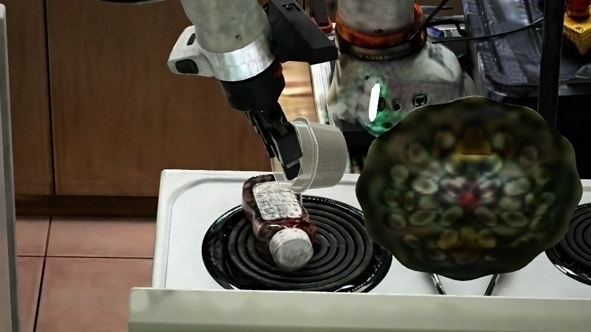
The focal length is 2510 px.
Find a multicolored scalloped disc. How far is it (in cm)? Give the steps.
Position in the image: (452, 174)
Edge pixels: (362, 210), (576, 166)
Size in the image = √((576 − 362)² + (210 − 166)²) = 218 px
True size ≈ 22.3 cm
Depth = focal length × true size / size in the image = 2510 × 22.3 / 218 = 256.8 cm
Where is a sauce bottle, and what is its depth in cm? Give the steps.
Position in the image: (272, 212)
Edge pixels: (251, 223), (302, 202)
Size in the image = √((302 − 251)² + (223 − 202)²) = 55 px
True size ≈ 7.3 cm
Depth = focal length × true size / size in the image = 2510 × 7.3 / 55 = 333.1 cm
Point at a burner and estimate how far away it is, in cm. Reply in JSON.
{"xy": [297, 285], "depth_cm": 318.1}
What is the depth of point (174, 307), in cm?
276.7
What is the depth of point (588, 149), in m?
3.595
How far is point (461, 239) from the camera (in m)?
2.583
